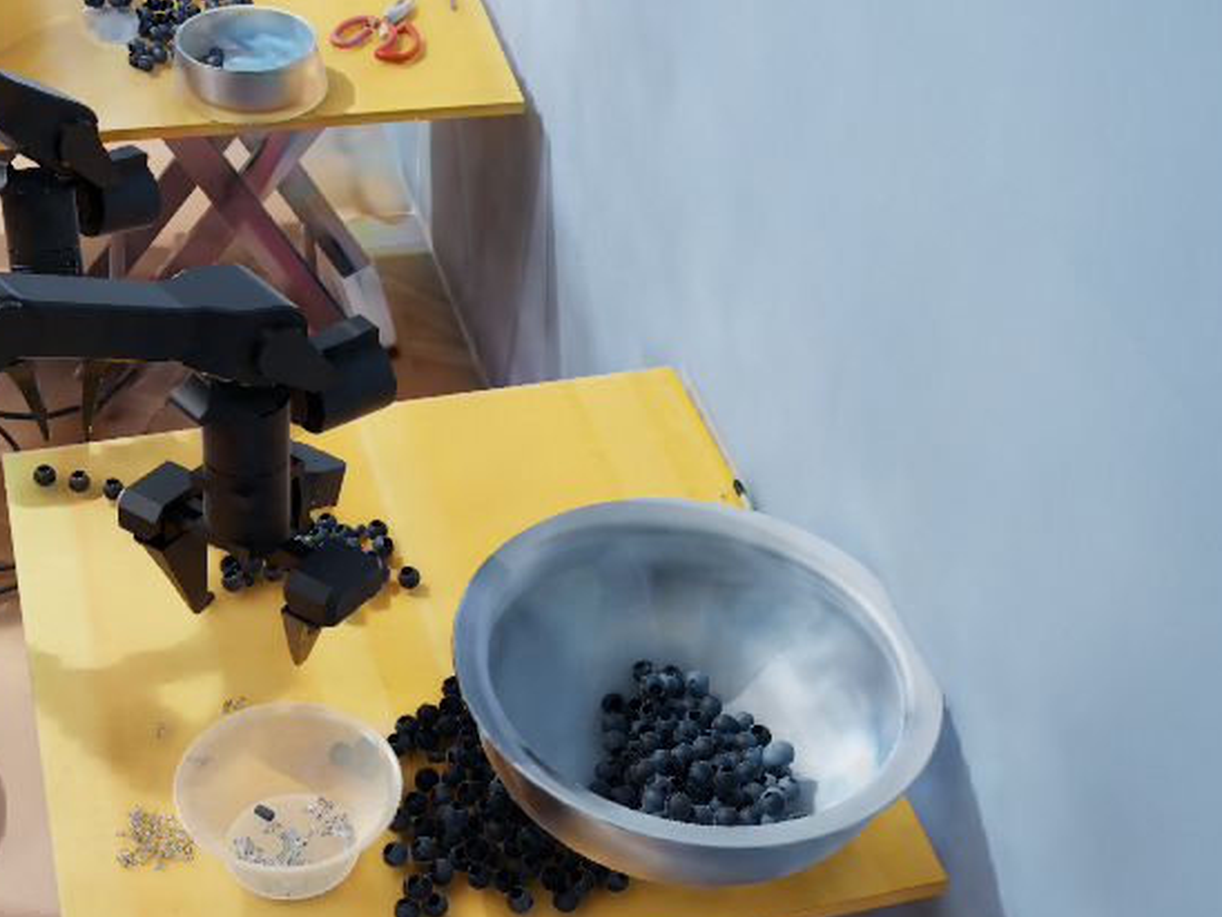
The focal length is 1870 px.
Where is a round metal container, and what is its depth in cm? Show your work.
Position in the image: (288, 83)
Edge pixels: (173, 64), (323, 64)
Size in pixels = 323 - 173 = 150 px
Actual size ≈ 15.5 cm
Distance from the camera = focal length * actual size / size in pixels = 1870 * 15.5 / 150 = 193.2 cm
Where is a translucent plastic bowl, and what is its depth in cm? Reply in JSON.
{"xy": [351, 755], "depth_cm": 126.7}
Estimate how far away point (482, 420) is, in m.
1.613
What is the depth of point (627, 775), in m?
1.292
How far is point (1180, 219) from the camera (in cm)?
89.9
